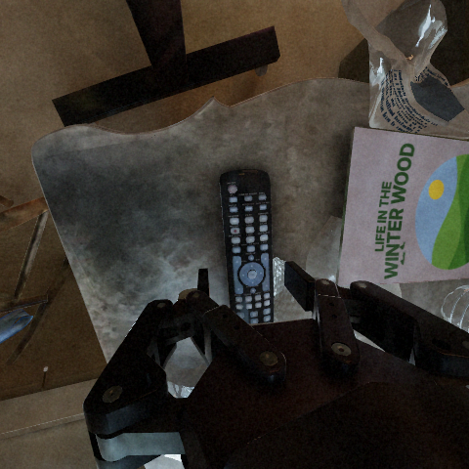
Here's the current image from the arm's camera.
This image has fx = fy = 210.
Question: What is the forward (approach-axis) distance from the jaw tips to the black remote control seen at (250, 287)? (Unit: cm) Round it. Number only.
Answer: 3

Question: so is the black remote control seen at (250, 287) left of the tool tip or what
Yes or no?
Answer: no

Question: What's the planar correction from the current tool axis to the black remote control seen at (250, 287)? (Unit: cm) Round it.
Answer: right 1, down 3

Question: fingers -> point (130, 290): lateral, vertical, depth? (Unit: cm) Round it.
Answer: left 11, down 4, forward 6

